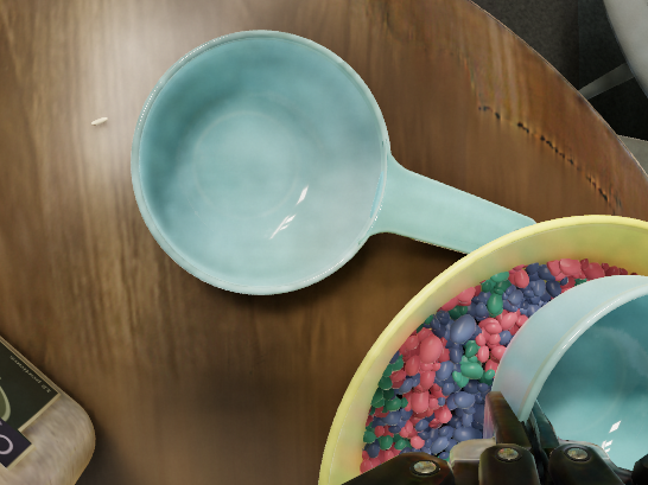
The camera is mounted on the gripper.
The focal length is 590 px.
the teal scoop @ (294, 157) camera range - 0.214 meters
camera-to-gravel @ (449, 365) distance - 0.190 meters
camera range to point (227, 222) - 0.208 meters
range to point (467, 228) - 0.207 meters
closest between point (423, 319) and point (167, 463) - point (423, 319)
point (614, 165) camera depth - 0.233 meters
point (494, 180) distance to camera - 0.227 meters
